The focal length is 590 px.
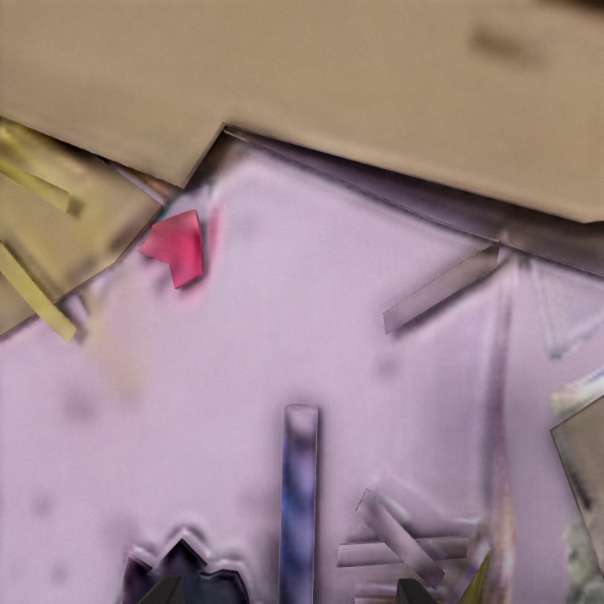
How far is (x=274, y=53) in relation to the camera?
0.452ft

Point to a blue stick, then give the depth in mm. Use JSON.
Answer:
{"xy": [300, 446], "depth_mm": 135}

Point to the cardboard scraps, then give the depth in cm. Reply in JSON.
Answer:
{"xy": [377, 517], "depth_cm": 13.0}

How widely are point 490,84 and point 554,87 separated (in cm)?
1.3

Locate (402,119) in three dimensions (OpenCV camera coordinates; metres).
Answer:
(0.022, -0.040, 0.131)

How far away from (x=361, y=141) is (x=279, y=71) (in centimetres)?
2.6

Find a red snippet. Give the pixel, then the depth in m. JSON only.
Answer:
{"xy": [180, 249], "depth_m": 0.144}

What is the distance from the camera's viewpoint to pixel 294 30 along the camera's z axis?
137 millimetres

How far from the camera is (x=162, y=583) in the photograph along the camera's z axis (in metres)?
0.092

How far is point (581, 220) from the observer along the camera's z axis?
12.2cm

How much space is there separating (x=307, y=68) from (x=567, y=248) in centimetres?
7.2

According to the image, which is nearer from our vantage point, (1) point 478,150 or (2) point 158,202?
(1) point 478,150

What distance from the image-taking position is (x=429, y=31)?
13.2 cm

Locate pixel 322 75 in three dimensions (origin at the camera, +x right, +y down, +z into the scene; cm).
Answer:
(0.5, -5.2, 13.5)

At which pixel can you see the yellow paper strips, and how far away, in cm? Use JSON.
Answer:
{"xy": [468, 598], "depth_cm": 13.1}

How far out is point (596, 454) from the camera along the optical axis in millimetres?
133

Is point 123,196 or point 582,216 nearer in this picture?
point 582,216

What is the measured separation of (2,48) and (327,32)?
8.0 centimetres

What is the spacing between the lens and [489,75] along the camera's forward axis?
0.129m

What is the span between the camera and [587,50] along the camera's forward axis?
0.126 meters
